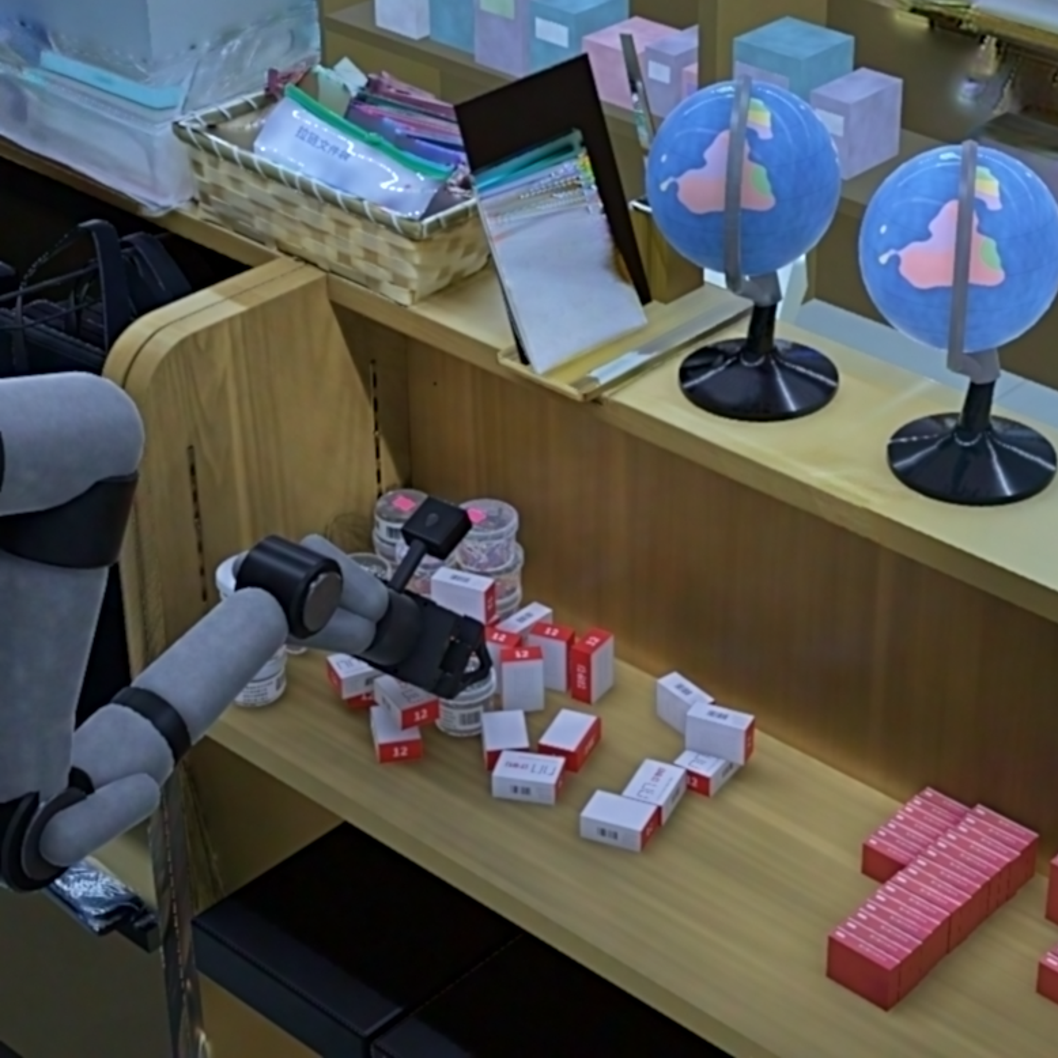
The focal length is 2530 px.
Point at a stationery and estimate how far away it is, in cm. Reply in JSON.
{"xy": [560, 208], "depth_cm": 198.3}
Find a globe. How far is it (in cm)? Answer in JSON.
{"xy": [762, 165], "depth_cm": 183.7}
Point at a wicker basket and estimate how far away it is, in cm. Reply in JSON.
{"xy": [231, 191], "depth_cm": 217.5}
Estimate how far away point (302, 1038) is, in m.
2.191
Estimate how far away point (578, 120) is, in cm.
201.0
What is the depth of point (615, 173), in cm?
204.0
